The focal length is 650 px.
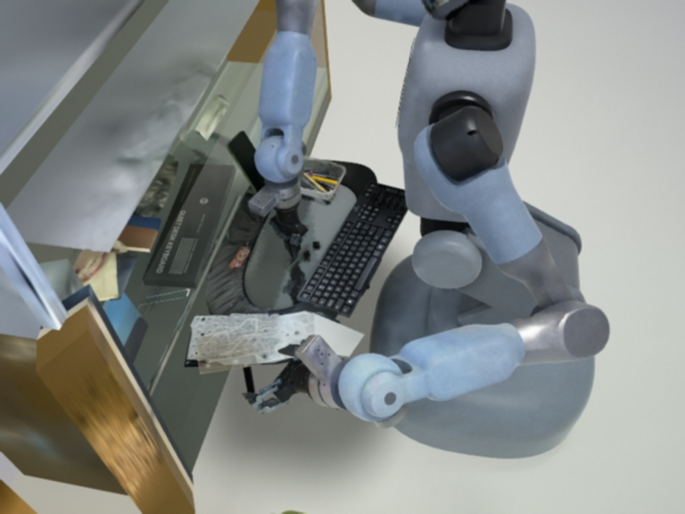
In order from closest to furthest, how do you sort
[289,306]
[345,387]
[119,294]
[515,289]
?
[345,387]
[515,289]
[289,306]
[119,294]

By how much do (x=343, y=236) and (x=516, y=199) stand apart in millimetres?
648

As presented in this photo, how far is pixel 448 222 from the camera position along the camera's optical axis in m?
1.339

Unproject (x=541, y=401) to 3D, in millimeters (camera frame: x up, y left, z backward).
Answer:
(-330, -457, -1493)

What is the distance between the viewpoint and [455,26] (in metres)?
1.041

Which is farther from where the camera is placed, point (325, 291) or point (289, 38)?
point (325, 291)

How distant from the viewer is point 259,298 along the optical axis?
150.0cm

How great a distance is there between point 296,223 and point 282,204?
0.082 metres

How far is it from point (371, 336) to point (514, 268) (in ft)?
2.328

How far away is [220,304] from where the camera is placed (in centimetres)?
148.7

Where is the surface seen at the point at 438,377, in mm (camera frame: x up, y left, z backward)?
(-171, -137, -930)

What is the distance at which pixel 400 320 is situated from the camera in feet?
5.420

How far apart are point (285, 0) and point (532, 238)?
0.659m

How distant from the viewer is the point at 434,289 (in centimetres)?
162.1

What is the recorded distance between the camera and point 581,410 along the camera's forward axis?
1530 millimetres

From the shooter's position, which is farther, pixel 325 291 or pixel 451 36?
pixel 325 291

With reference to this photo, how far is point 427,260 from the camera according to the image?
132.4cm

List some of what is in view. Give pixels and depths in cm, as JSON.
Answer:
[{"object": "dark wrinkled fabric", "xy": [231, 294], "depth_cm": 150.5}, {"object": "brown rectangular block", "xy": [140, 236], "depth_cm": 169.1}, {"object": "clear plastic tub", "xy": [335, 168], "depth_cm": 174.3}, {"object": "whitish keyboard membrane sheet", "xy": [199, 330], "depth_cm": 143.0}, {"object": "black keyboard", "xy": [325, 281], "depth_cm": 150.2}]
